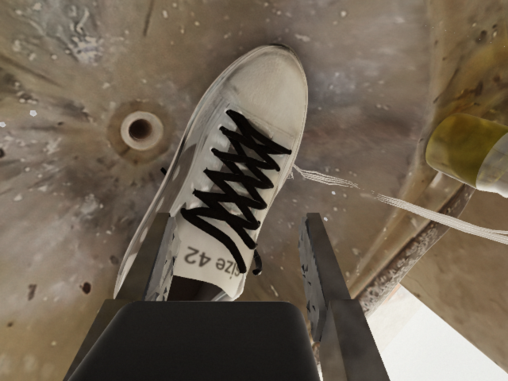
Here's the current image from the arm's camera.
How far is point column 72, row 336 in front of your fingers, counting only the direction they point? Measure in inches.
3.1 inches
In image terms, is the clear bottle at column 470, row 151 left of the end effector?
no
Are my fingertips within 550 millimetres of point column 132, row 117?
yes
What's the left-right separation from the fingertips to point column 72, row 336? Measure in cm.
16.2 centimetres to the left
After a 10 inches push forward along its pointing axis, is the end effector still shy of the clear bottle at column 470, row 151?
no
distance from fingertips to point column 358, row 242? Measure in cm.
26.6 centimetres
